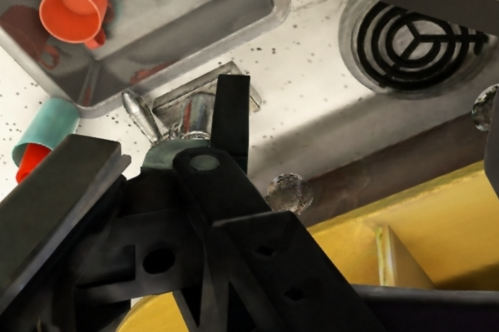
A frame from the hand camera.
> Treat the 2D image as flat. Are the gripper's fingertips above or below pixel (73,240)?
In the 2D image, the gripper's fingertips are above pixel (73,240).
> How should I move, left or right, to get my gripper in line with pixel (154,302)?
From what I can see, left.
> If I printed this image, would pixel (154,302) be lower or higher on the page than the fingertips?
In the image, pixel (154,302) appears lower than the fingertips.
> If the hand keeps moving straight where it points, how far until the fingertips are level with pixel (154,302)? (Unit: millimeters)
250 millimeters.
